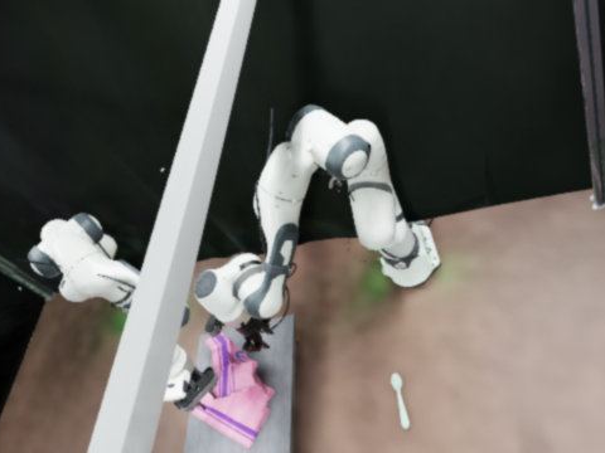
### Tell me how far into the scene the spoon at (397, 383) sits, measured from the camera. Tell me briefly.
Roughly 1.60 metres.

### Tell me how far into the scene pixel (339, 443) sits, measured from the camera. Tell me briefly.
Roughly 1.58 metres.

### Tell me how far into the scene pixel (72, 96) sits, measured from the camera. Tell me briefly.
Roughly 1.61 metres.

